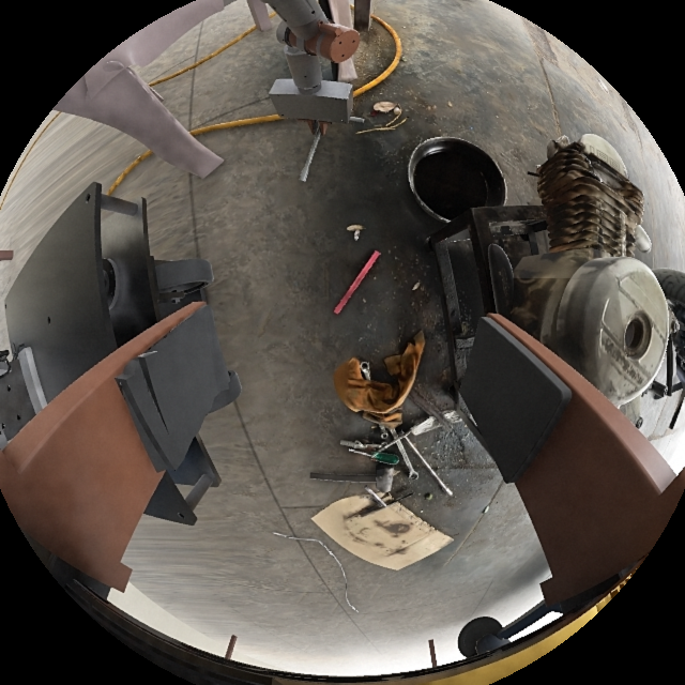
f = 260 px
### how far away is the point at (x=88, y=328) from the camera in this shot
[A] 32 centimeters [B] 20 centimeters [C] 86 centimeters [D] 52 centimeters
B

### Give the depth of the point at (x=176, y=263) relative to the camera.
[A] 39 centimeters [B] 18 centimeters
A

### Compute the depth of the point at (x=626, y=284) in camera coordinates.
[A] 18 centimeters [B] 4 centimeters [C] 11 centimeters [D] 6 centimeters
C

### Find the depth of the motorcycle engine at (x=595, y=287).
[A] 25 centimeters [B] 12 centimeters
B

### I need to know which is nearer the camera, the orange rag at (x=380, y=402) or the black metal engine stand at (x=481, y=241).
[A] the orange rag [B] the black metal engine stand
B

### Would you say the beige sheet at (x=371, y=541) lies more than 50 centimeters from where the camera is?
[A] Yes [B] No
A

